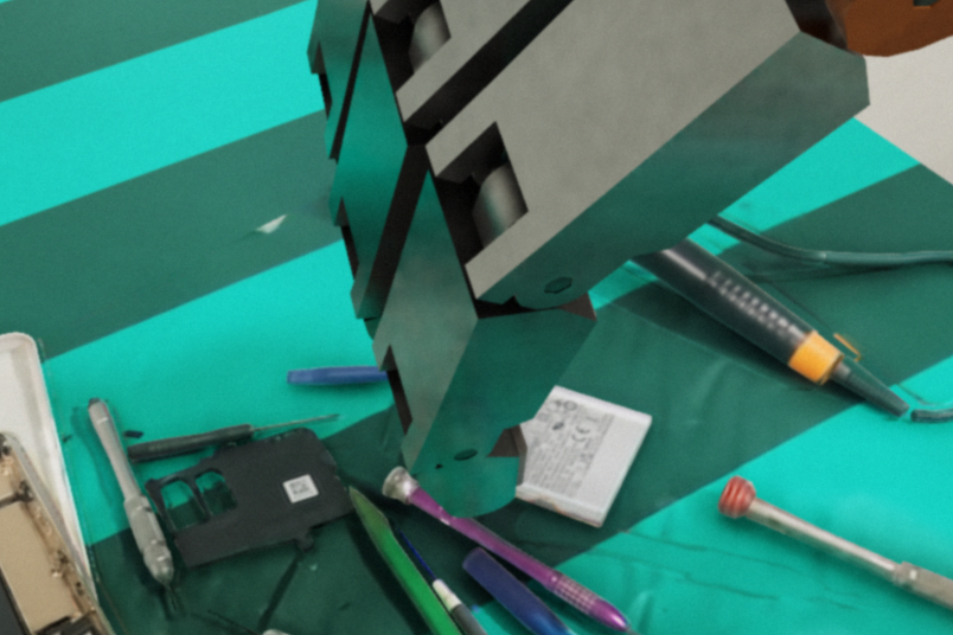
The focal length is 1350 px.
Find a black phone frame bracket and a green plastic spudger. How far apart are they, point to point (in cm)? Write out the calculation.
Black phone frame bracket: pixel (301, 491), depth: about 46.9 cm
Green plastic spudger: pixel (372, 519), depth: about 45.5 cm
Offset across the image: about 2.5 cm
Depth offset = 46.9 - 45.5 = 1.4 cm
Total distance = sqrt(offset across the image^2 + depth offset^2) = sqrt(2.5^2 + 1.4^2) = 2.9 cm
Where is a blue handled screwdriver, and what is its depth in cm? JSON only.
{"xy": [474, 564], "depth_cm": 43.6}
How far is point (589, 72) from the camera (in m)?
0.20
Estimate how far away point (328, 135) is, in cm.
30.7
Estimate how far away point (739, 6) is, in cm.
18.1
